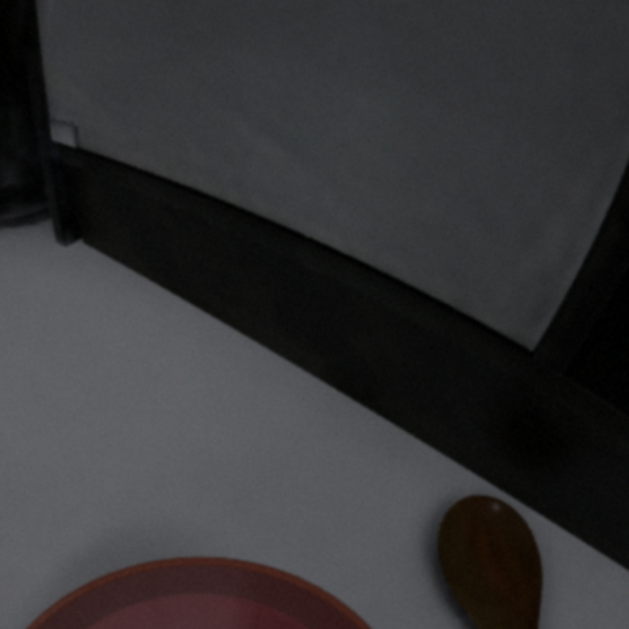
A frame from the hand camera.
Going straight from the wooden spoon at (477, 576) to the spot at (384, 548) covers 1.7 inches.
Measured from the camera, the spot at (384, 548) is 7.2 inches away.
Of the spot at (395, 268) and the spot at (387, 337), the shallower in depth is the spot at (395, 268).
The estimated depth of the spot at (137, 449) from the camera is 7.6 inches.
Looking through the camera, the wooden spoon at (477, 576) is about 6.8 inches away.
